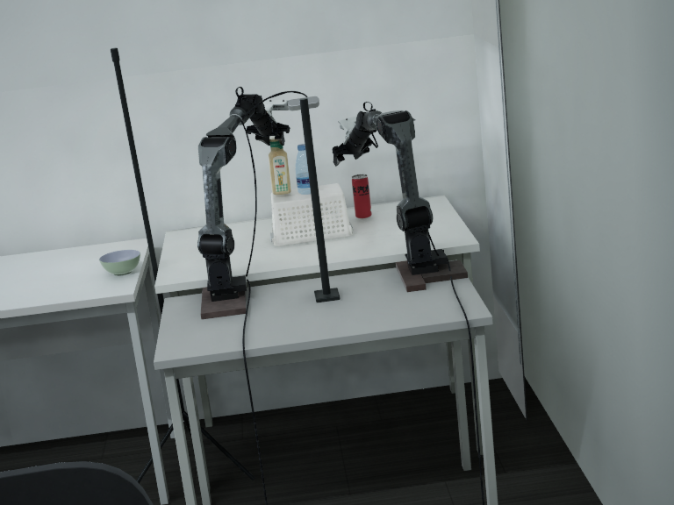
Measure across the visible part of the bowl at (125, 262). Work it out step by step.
Physical size ≈ 11.7 cm
Edge pixels: (101, 265), (139, 260)
Size in pixels = sqrt((139 - 101)^2 + (265 - 260)^2) = 38 px
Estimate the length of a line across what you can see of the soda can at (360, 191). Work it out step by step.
Physical size ≈ 15.6 cm
Edge pixels: (359, 174), (364, 219)
Size in pixels = sqrt((364 - 359)^2 + (219 - 174)^2) = 45 px
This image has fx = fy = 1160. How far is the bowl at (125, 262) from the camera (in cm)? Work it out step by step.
Distance = focal length * physical size / size in pixels = 1160 * 11.7 / 38 = 357.2 cm
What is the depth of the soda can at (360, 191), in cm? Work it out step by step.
Distance = focal length * physical size / size in pixels = 1160 * 15.6 / 45 = 402.1 cm
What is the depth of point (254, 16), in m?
3.92
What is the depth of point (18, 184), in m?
4.01
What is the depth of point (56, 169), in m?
4.01
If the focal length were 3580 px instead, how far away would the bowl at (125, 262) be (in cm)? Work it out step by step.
Distance = focal length * physical size / size in pixels = 3580 * 11.7 / 38 = 1102.3 cm
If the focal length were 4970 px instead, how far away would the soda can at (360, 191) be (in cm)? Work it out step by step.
Distance = focal length * physical size / size in pixels = 4970 * 15.6 / 45 = 1722.9 cm
